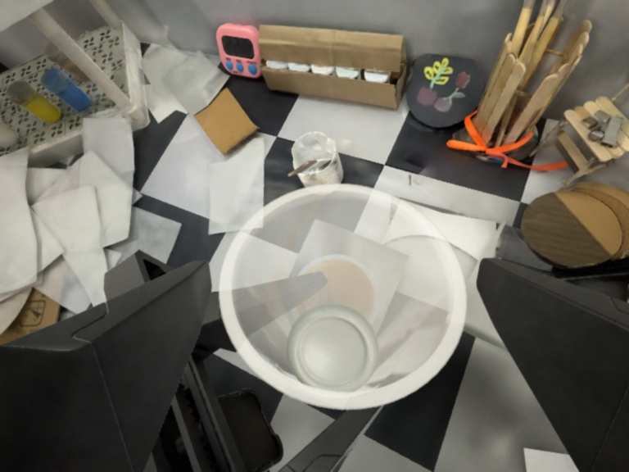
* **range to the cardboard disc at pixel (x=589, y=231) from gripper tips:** 30.5 cm
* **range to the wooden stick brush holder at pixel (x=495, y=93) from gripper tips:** 28.8 cm
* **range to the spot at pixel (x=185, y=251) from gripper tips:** 34.2 cm
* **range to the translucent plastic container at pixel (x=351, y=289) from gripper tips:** 6.4 cm
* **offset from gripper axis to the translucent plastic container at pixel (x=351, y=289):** 0.9 cm to the right; 3.7 cm down
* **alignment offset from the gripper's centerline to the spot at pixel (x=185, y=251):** 15.9 cm to the left; 12.2 cm down
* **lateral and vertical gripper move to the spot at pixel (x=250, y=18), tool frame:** 8.8 cm to the left; 13.5 cm up
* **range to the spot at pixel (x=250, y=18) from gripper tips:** 44.6 cm
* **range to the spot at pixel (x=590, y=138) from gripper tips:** 31.1 cm
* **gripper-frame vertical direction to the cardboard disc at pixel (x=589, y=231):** down
